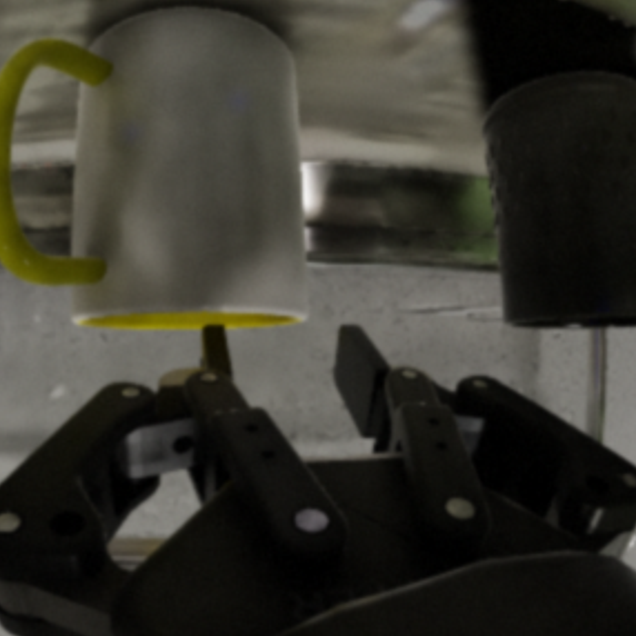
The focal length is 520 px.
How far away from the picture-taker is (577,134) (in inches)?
7.44

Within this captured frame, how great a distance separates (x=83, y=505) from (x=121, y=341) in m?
0.298

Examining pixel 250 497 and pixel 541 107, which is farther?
pixel 541 107

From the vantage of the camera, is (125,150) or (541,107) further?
(541,107)

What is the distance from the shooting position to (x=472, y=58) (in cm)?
19.0

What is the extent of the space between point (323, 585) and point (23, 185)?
28.8cm

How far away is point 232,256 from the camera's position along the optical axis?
144 mm

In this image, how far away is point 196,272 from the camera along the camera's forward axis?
14.0 centimetres

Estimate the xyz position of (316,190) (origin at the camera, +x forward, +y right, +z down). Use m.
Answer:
(0.311, 0.001, -0.077)

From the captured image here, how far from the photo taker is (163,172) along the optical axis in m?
0.140

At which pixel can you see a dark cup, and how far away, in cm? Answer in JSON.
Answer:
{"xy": [603, 216], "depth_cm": 18.4}

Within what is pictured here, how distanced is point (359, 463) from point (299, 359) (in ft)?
0.949

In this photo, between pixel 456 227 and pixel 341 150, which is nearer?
pixel 341 150

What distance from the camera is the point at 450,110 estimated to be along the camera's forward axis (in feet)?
0.779

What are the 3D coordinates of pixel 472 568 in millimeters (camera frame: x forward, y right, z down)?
(44, 15, 23)

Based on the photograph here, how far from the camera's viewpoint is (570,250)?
0.192m

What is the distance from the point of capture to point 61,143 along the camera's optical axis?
0.241 meters

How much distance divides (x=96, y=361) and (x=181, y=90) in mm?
258
